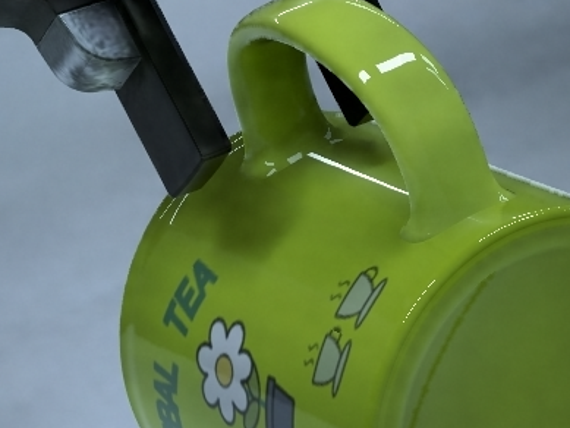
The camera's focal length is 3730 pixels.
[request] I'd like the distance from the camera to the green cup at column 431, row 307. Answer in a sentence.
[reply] I'd estimate 0.673m.
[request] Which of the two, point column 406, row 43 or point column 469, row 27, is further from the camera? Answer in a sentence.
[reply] My answer is point column 469, row 27.
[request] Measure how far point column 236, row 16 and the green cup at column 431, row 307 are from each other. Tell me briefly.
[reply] About 0.496m, straight-line.
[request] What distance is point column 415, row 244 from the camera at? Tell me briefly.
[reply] 0.686m.
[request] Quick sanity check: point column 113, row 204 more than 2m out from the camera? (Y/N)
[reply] N
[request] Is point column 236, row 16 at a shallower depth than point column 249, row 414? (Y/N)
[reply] N
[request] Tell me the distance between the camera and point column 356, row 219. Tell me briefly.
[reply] Looks like 0.704m.
